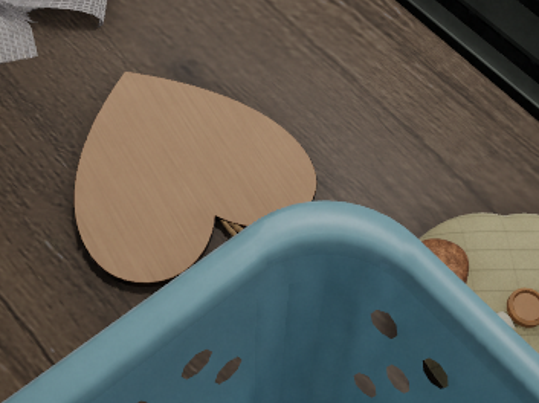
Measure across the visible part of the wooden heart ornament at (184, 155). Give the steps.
Physical size ~ 6.9 cm
Edge pixels: (74, 218), (260, 112)
Size in the image = sqrt((260 - 74)**2 + (218 - 112)**2) = 214 px
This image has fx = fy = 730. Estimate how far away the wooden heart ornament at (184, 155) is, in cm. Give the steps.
Depth = focal length * physical size / size in the image = 730 * 6.9 / 214 = 23.5 cm
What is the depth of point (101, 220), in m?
0.219
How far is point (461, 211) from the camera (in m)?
0.250
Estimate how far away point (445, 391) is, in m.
0.149
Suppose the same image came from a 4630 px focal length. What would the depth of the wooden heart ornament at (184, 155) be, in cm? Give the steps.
Depth = focal length * physical size / size in the image = 4630 * 6.9 / 214 = 149.3 cm
